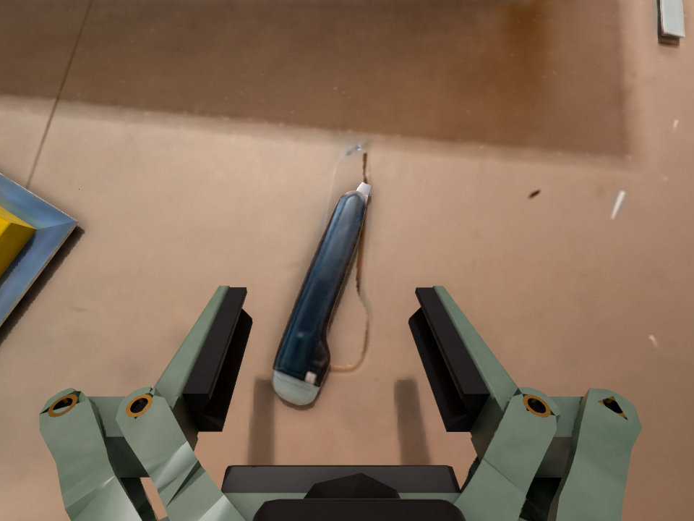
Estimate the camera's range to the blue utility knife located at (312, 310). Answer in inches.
6.9 in from the camera.
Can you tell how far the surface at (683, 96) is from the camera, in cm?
Looks like 24.3 cm.
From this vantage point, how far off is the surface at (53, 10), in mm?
Its depth is about 207 mm.
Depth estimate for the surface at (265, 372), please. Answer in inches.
I'd say 7.1 in.
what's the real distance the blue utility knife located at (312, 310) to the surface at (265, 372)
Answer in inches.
I'd say 2.1 in.
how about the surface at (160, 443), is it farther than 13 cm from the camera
no
